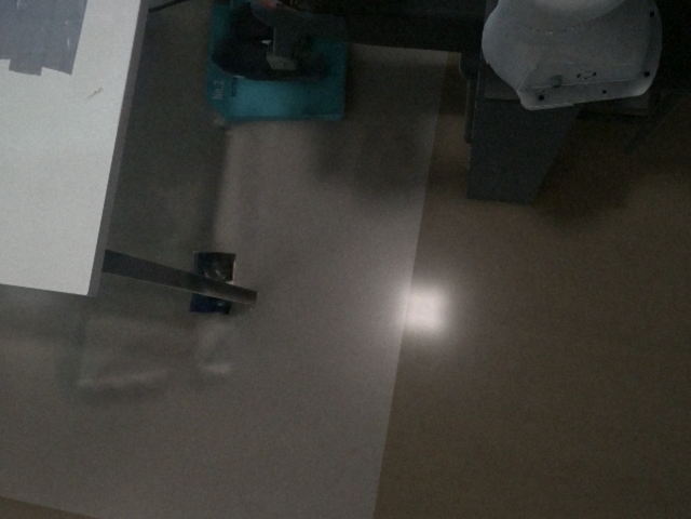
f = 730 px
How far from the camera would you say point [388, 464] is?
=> Its depth is about 5.1 ft.
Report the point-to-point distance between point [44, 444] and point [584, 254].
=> My estimate is 4.2 ft.
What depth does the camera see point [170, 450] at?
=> The camera is 5.3 ft from point [170, 450].
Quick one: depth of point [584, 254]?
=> Looks like 5.1 ft.
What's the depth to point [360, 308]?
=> Roughly 5.3 ft.
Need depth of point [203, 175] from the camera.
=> Maybe 5.6 ft.
